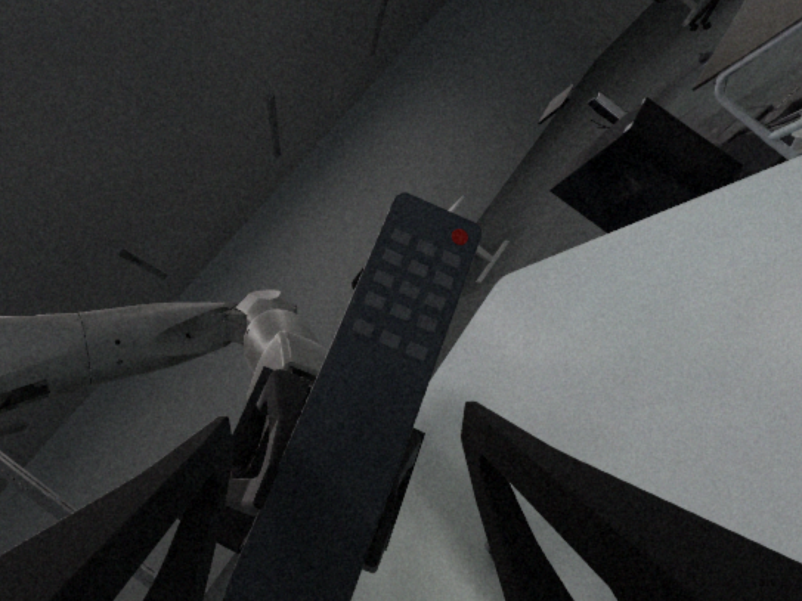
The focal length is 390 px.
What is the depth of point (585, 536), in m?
0.059
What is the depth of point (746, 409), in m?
0.238
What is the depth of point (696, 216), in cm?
40.5
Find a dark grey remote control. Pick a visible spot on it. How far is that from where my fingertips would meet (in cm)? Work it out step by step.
Where the fingertips would meet: at (347, 428), depth ≈ 11.2 cm
Dark grey remote control: at (300, 563), depth ≈ 12.2 cm
Forward = object depth - fingertip depth = 12.2 - 11.2 = 1.0 cm
Right of the fingertips ≈ -1.5 cm
Down from the fingertips ≈ 4.6 cm
Total distance = √(forward² + right² + down²) = √(1.0² + (-1.5)² + 4.6²) = 4.9 cm
